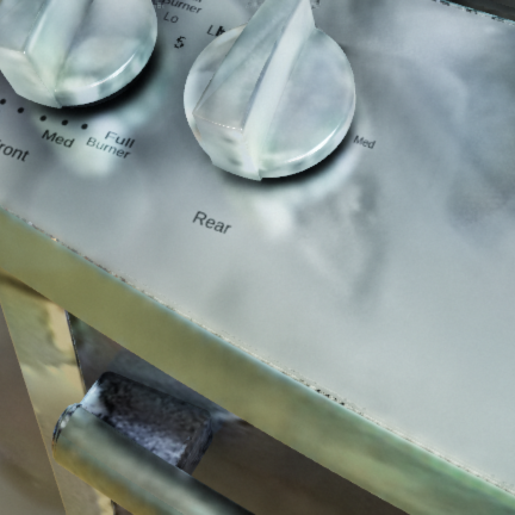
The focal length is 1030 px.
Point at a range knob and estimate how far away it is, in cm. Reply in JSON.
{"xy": [247, 105], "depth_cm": 28.0}
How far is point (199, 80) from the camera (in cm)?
30.9
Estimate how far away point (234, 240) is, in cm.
30.5
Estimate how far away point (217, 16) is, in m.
0.336
